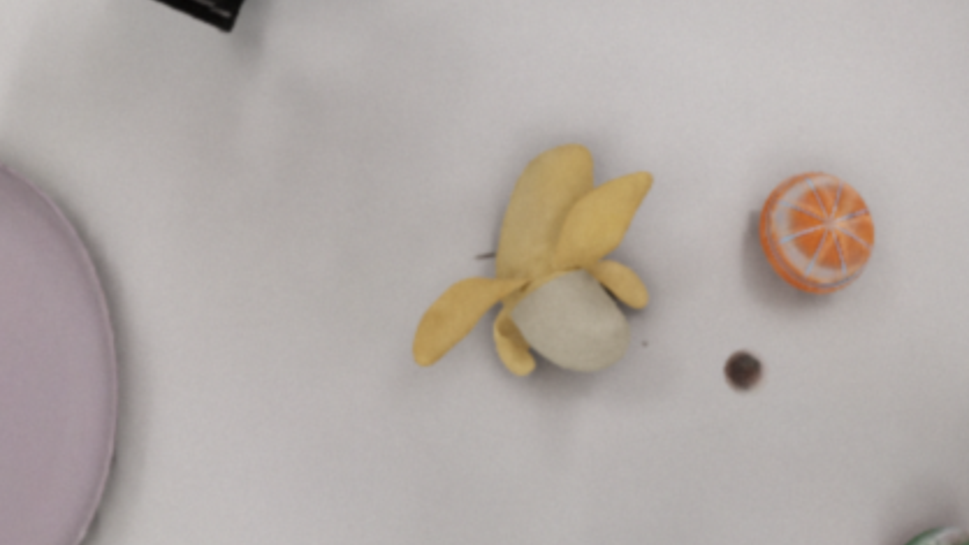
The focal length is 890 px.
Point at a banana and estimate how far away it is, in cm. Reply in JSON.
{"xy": [564, 214], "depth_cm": 38.5}
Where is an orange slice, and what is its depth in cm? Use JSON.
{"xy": [828, 256], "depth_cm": 38.7}
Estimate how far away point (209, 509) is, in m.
0.396
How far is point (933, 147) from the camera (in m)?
0.441
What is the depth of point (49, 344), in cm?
41.6
